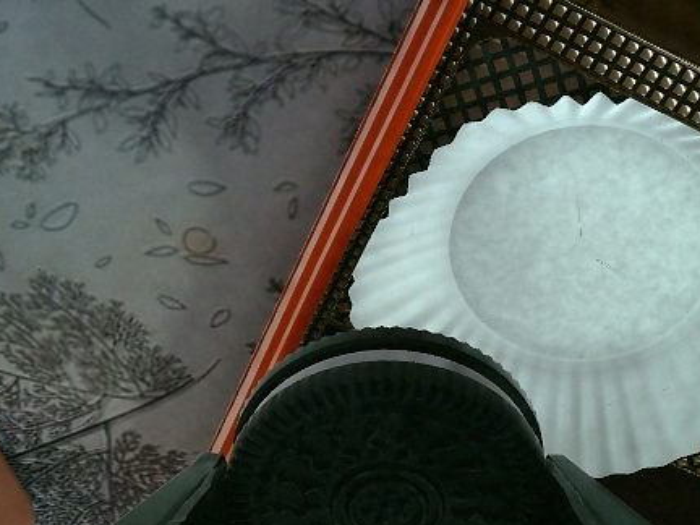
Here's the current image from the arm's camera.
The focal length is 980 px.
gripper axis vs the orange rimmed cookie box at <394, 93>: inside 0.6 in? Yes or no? no
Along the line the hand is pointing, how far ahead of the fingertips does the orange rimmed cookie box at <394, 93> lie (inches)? 1.7 in
